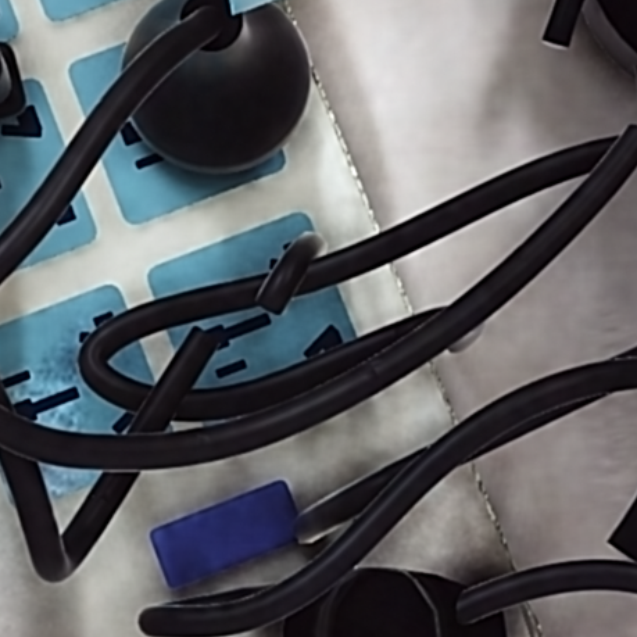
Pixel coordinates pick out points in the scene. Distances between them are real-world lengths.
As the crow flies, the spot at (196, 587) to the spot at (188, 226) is 6.9 cm.
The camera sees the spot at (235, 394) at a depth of 40.0 cm.
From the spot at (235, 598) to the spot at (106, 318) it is 6.1 cm.
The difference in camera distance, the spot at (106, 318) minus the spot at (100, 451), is 7.9 cm.
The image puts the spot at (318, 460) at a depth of 43.2 cm.
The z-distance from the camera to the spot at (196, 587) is 42.8 cm.
